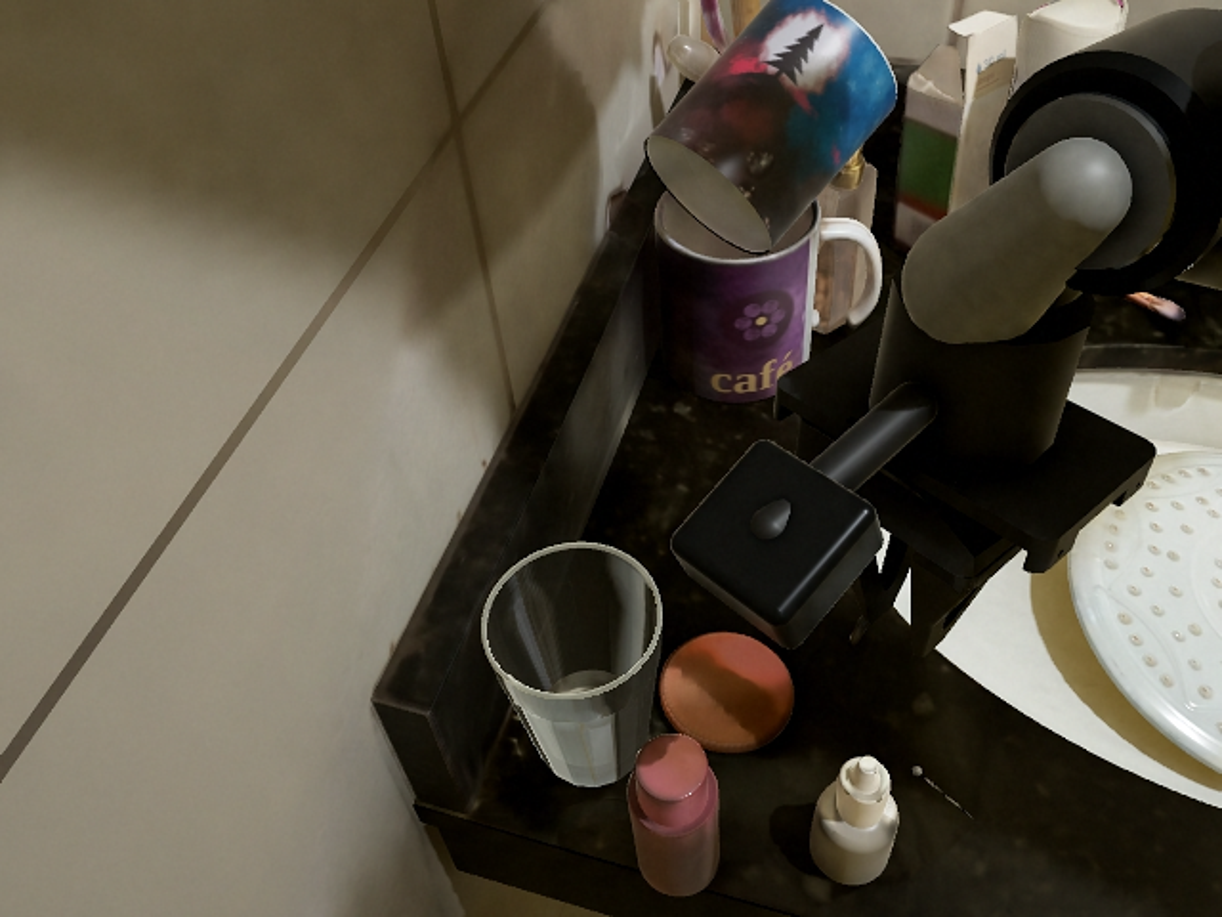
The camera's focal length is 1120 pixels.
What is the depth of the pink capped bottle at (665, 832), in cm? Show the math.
Actual size ≈ 3.0 cm
Edges: (633, 835), (717, 829)
Size in pixels = √((717 − 633)² + (835 − 829)²) = 84 px
Distance = focal length × actual size ÷ size in pixels = 1120 × 3.0 ÷ 84 = 40.0 cm
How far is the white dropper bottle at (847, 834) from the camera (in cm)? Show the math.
Actual size ≈ 3.0 cm
Edges: (811, 826), (893, 845)
Size in pixels = √((893 − 811)² + (845 − 826)²) = 84 px
Distance = focal length × actual size ÷ size in pixels = 1120 × 3.0 ÷ 84 = 40.0 cm
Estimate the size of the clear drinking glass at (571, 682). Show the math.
Actual size ≈ 10.0 cm
Edges: (571, 542), (571, 782)
Size in pixels = 782 − 542 = 240 px
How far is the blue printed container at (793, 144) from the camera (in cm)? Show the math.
Actual size ≈ 11.6 cm
Edges: (691, 213), (859, 24)
Size in pixels = √((859 − 691)² + (213 − 24)²) = 253 px
Distance = focal length × actual size ÷ size in pixels = 1120 × 11.6 ÷ 253 = 51.4 cm
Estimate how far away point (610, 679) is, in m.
0.481
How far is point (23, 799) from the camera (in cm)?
24.5
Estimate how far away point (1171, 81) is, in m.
0.240
